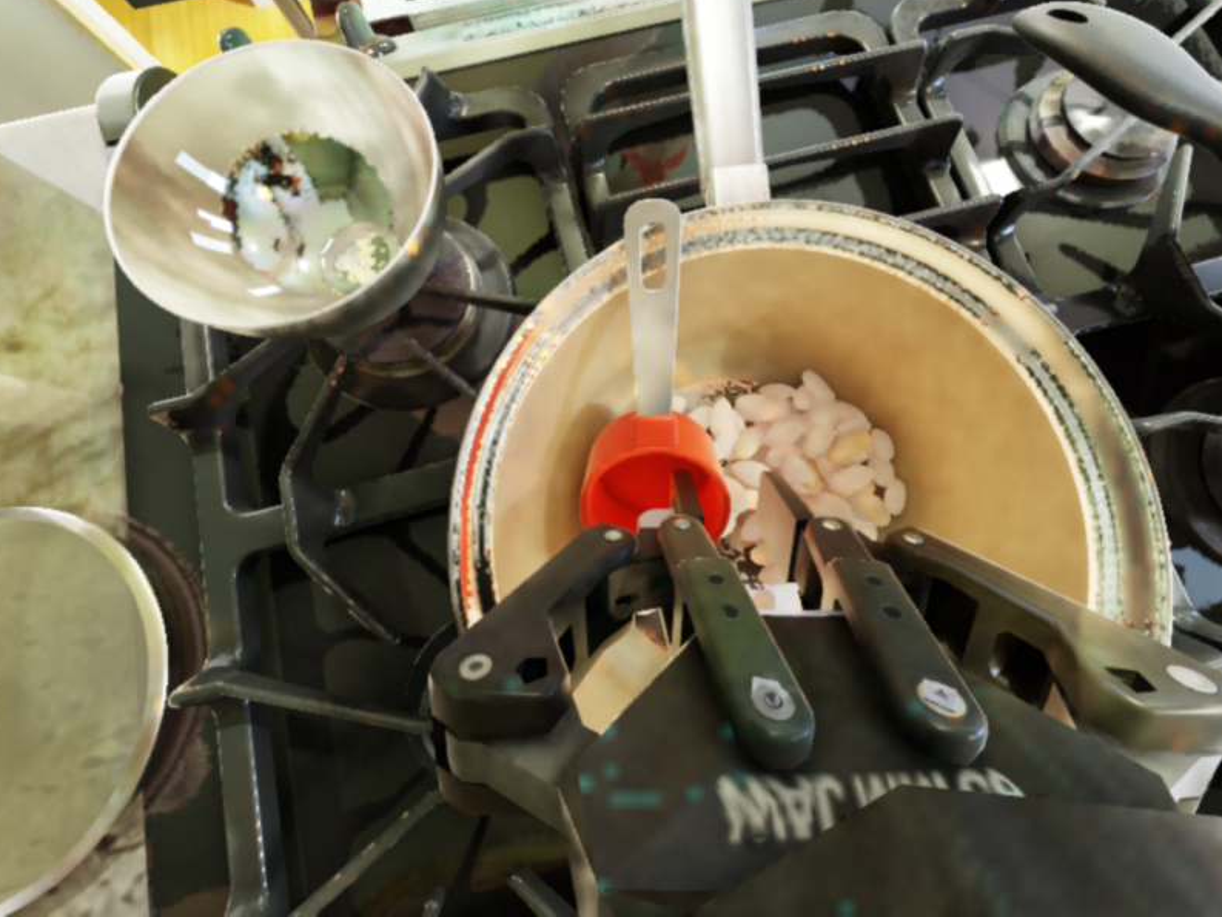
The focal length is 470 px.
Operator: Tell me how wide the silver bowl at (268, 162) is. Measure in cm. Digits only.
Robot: 12.7
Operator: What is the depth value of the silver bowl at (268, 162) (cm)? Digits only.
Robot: 21.6
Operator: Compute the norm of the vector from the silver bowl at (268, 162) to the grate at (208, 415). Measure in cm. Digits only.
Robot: 12.5
